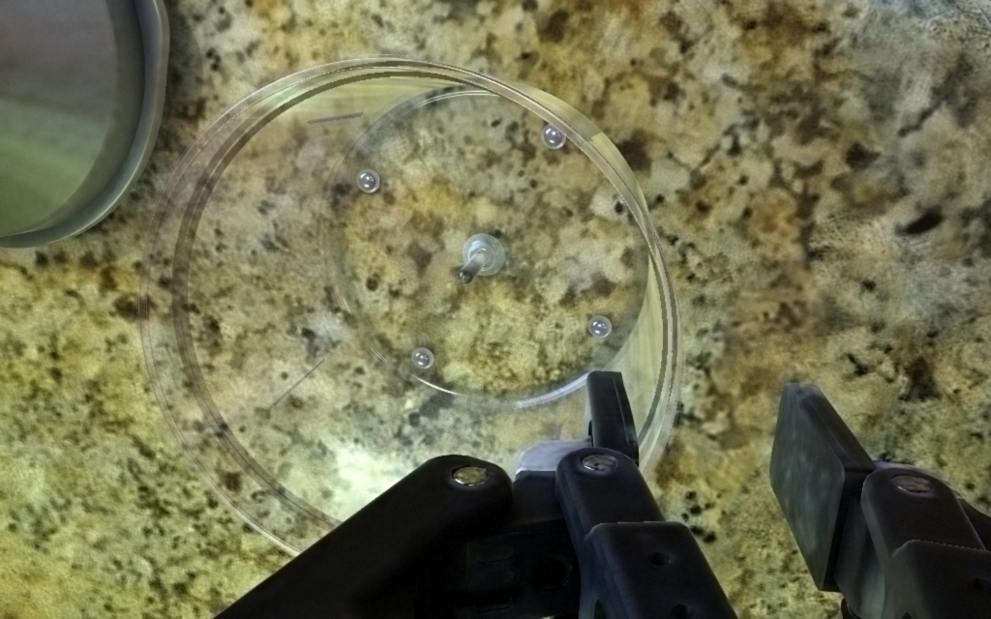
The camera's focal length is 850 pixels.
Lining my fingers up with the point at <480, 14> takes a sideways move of 2.1 inches to the left.
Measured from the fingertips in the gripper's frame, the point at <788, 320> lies 2.0 inches to the right, 0.7 inches down and 4.9 inches forward.
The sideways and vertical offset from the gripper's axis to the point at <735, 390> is 1.4 inches to the right and 1.8 inches down.
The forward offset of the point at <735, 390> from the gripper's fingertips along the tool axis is 5.0 inches.
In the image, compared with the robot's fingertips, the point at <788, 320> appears higher.
